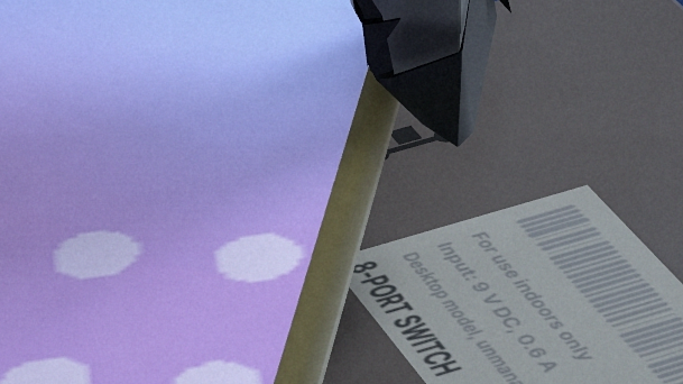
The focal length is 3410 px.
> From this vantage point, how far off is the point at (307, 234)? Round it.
0.39 m
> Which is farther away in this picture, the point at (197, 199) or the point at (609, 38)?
The point at (609, 38)
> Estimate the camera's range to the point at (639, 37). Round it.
0.50 m
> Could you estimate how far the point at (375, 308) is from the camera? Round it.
0.44 m
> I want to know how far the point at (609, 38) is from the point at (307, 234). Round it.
0.12 m
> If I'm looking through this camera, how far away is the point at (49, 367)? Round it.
0.37 m
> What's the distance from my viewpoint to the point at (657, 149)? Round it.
0.47 m
